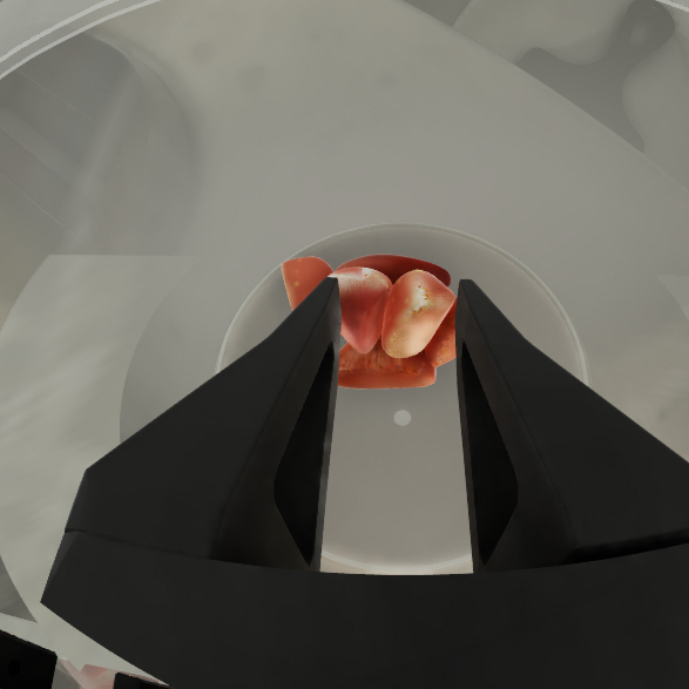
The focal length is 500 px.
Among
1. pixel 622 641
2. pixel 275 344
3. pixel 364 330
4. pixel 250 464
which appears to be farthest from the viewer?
pixel 364 330

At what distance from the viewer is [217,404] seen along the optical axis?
6.6cm

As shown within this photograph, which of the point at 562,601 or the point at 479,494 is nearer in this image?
the point at 562,601

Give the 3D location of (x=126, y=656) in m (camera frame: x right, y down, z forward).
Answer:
(-0.022, 0.032, 0.040)

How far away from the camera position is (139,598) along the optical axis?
4.3cm

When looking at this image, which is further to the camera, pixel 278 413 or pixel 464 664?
pixel 278 413

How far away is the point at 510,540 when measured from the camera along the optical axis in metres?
0.067

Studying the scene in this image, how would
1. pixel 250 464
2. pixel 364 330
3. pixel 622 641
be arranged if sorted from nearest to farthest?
pixel 622 641 → pixel 250 464 → pixel 364 330

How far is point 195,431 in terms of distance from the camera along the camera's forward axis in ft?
0.197

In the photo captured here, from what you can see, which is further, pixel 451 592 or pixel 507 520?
pixel 507 520

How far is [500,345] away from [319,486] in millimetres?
48

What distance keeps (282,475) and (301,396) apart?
0.095ft

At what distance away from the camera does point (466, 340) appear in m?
0.099

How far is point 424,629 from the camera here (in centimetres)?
4.0

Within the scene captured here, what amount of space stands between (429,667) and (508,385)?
0.134 feet

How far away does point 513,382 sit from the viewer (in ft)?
0.223

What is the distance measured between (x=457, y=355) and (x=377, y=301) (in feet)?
0.122

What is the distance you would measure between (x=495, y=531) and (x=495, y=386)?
1.45 inches

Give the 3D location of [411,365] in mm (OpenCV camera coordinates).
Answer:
(21, 7, 159)

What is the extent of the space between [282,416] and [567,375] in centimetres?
4.2

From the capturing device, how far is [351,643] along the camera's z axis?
40 mm

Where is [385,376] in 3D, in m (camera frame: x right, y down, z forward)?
(0.013, 0.010, 0.162)

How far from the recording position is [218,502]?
4.9cm
